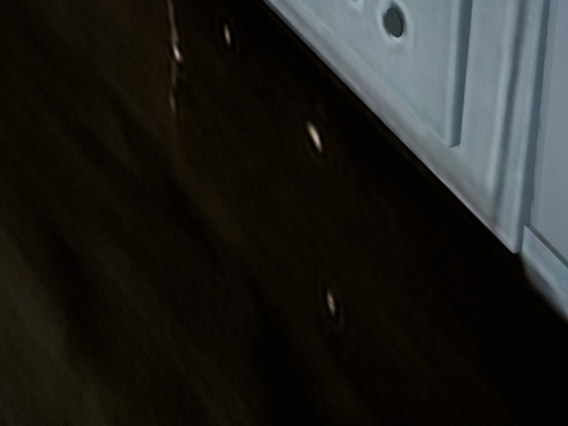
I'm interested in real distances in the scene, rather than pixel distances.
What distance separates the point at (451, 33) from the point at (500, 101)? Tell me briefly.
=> Around 2.0 centimeters, point to point.
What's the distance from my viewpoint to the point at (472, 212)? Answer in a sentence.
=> The depth is 53.5 centimeters.
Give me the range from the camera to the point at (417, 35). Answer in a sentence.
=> That's 52.7 centimeters.
